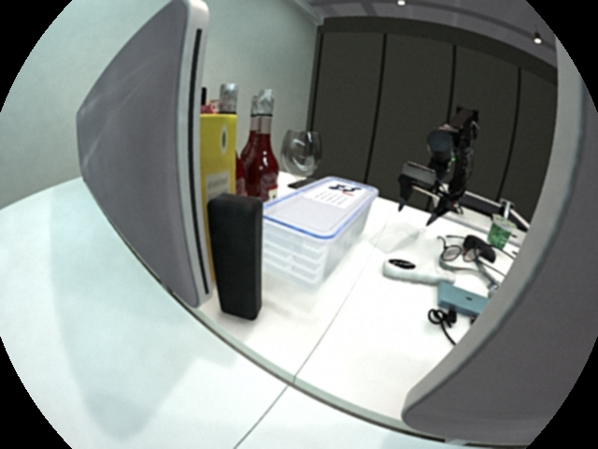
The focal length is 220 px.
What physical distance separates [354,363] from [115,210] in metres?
0.467

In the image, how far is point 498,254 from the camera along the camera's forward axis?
0.474m

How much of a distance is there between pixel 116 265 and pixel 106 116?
262 millimetres

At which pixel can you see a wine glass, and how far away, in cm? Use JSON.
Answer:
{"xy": [301, 147], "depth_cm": 44.8}

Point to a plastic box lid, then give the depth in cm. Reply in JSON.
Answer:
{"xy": [309, 217], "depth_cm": 30.4}

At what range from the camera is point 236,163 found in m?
0.363

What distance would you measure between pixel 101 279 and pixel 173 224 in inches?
10.13

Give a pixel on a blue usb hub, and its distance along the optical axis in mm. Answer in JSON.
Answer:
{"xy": [461, 301], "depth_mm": 285}

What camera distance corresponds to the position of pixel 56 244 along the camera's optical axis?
293 mm

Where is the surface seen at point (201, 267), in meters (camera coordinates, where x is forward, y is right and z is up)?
(0.192, -0.093, -0.041)

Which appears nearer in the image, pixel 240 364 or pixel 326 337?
pixel 240 364

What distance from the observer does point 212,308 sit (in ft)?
0.880

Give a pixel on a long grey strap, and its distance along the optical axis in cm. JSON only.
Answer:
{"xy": [479, 266], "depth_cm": 40.1}

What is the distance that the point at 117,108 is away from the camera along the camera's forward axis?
0.193 m

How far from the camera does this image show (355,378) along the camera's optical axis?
196 millimetres

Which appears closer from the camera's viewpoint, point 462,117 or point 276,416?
point 276,416

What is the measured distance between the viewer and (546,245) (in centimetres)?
4.6

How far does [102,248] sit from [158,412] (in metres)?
0.368

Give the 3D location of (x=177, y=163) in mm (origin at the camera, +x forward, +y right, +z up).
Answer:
(143, -90, 46)

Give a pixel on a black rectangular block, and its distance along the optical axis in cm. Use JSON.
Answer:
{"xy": [227, 247], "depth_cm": 20.9}

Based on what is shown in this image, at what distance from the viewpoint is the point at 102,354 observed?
6.12 inches

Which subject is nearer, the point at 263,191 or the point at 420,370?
the point at 420,370
